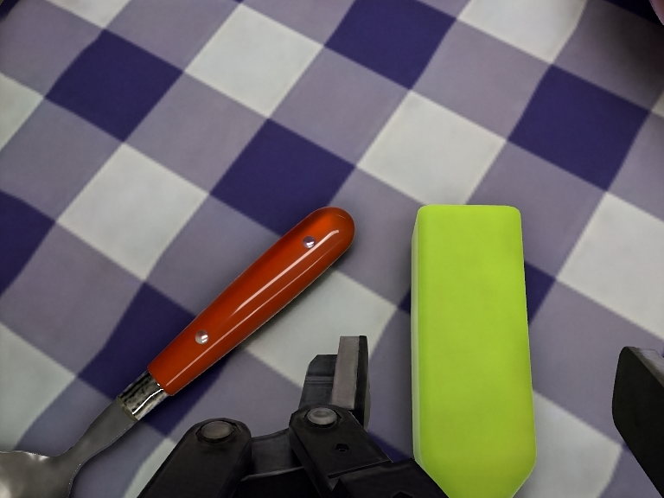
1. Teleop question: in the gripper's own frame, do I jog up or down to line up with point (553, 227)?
To aim directly at point (553, 227), the end effector must shift, in its own frame, up.
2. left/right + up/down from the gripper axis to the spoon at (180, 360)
To center the spoon at (180, 360) on the tool axis, the gripper moves 9.5 centimetres left and 2.2 centimetres down.
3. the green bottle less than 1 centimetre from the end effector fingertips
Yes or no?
No.
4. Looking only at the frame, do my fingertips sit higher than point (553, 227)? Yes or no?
No.
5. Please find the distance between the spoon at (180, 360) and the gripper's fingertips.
Close to 10.6 centimetres.
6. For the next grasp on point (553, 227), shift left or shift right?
Point (553, 227)? right.
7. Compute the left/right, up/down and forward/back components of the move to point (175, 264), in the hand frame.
I'd say 10.5 centimetres left, 0.3 centimetres up and 7.1 centimetres forward.
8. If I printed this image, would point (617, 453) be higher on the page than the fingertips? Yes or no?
No.
